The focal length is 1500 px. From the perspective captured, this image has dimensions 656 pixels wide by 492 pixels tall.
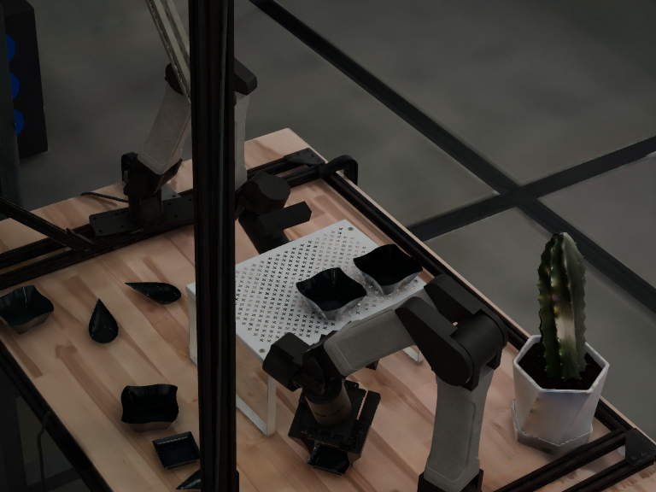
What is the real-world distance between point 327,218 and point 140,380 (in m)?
0.550

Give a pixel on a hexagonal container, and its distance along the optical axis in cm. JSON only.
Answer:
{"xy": [524, 438], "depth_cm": 231.3}

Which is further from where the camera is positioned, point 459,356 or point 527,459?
point 527,459

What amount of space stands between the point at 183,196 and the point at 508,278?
1459 millimetres

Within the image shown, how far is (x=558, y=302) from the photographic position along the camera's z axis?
2.183 meters

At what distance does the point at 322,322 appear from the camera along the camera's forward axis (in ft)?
7.571

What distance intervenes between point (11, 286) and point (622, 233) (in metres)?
2.124

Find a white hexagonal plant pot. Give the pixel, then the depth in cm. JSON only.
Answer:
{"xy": [547, 383], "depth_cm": 224.4}

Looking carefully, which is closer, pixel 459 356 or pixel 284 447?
pixel 459 356

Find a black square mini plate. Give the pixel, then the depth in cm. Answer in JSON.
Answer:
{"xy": [182, 452], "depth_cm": 228.7}

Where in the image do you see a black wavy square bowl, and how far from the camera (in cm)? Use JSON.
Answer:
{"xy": [31, 303], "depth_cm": 255.2}

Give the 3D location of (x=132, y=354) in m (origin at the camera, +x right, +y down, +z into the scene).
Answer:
(-0.321, 0.179, 2.469)

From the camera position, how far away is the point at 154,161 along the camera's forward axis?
2.599 meters

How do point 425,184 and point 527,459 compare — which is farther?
point 425,184

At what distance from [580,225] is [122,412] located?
217.6 cm

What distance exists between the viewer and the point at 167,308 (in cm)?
256.7

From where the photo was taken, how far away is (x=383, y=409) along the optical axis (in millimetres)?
2381

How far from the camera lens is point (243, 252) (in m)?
2.701

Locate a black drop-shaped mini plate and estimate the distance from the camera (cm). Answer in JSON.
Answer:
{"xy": [159, 294], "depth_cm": 259.6}

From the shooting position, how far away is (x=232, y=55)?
1.478m

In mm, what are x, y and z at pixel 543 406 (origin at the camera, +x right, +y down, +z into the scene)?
(323, 240, 2247)

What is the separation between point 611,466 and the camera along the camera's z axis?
2263 mm
